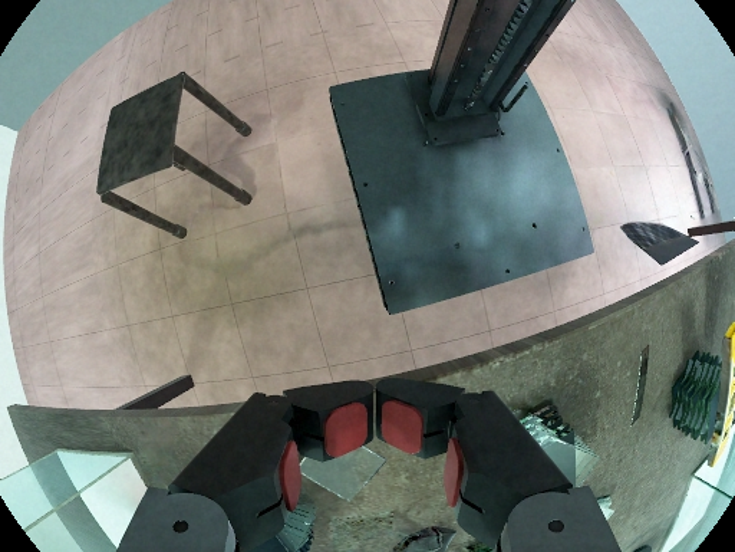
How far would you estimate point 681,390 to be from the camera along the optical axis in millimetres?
212

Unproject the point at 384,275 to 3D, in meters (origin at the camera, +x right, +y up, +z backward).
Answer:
(0.031, 0.001, -0.557)

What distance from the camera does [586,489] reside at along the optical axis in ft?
0.219

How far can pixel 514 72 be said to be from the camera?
1.233 ft

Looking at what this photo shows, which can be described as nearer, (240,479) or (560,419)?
(240,479)

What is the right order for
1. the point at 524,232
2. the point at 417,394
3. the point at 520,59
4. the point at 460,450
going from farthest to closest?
the point at 524,232
the point at 520,59
the point at 417,394
the point at 460,450

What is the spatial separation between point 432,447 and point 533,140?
67.5 cm

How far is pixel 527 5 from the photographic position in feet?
0.704

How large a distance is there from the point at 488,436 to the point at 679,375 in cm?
40.1

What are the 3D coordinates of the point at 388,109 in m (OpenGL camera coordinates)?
(0.045, 0.354, -0.562)

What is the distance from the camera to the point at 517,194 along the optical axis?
0.556m

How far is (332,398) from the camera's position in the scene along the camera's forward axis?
0.163 meters

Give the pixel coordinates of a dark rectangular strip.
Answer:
(642, 355)

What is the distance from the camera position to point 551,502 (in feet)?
0.219

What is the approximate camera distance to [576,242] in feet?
1.817

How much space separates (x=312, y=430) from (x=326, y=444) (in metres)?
0.012

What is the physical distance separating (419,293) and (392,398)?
0.401 meters

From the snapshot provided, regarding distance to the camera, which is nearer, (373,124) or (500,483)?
(500,483)
